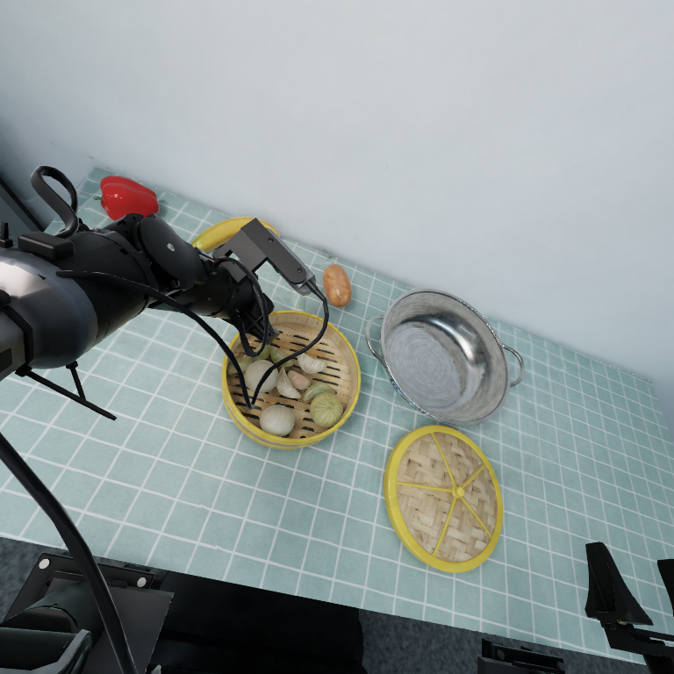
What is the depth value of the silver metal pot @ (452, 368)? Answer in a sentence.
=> Relative to the camera, the silver metal pot @ (452, 368) sits at a depth of 65.3 centimetres.
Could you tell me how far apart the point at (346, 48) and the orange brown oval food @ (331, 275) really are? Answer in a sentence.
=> The estimated distance from the orange brown oval food @ (331, 275) to the point at (346, 48) is 32.5 centimetres.
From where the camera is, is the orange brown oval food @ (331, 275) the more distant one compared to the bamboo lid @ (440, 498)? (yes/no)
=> yes
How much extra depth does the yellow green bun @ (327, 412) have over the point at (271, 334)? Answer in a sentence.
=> The depth of the yellow green bun @ (327, 412) exceeds that of the point at (271, 334) by 11.0 centimetres.
